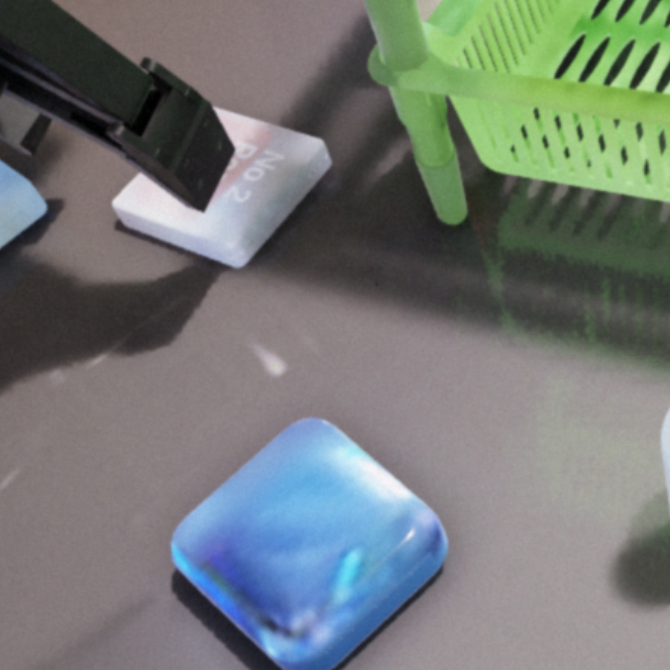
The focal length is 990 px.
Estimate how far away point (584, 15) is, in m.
0.410
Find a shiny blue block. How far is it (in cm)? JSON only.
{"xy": [343, 554], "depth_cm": 28.6}
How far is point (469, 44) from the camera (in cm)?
36.0
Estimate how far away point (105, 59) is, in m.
0.287
